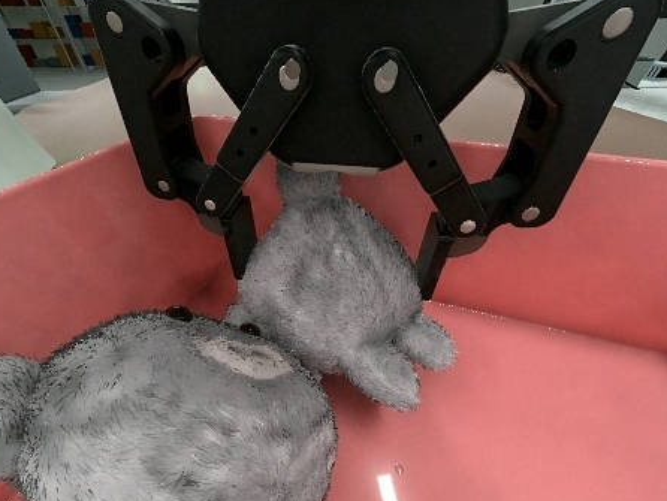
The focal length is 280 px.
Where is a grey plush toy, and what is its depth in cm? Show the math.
Position in the image: (305, 281)
Opposite edges: (260, 236), (449, 335)
Span in pixels = √((449 - 260)² + (335 - 236)²) = 213 px
True span ≈ 9.9 cm
Depth = focal length · true span / span in pixels = 280 · 9.9 / 213 = 13.0 cm
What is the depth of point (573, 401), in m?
0.14
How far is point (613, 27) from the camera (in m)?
0.06
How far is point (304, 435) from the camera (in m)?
0.08
